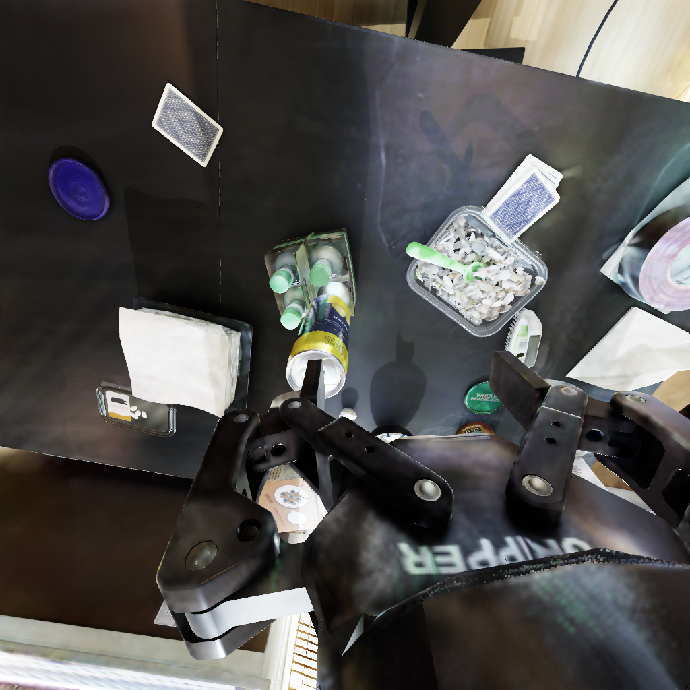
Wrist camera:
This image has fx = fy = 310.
Give the end-effector-frame move to point [339, 135], all three parts.
(A) right: 1 inch, up: 7 inches and forward: 15 inches
(B) left: 1 inch, up: 7 inches and forward: 15 inches
(C) right: 1 inch, down: 7 inches and forward: 15 inches
(D) left: 1 inch, down: 7 inches and forward: 15 inches
B
How far must I translate sideways so my jaws align with point [345, 155]?
(A) right: 1 inch
(B) left: 1 inch
B
How far ahead, along the approach direction, is point [399, 172] from the gripper fingers?
(A) 7 inches
(B) 15 inches
B
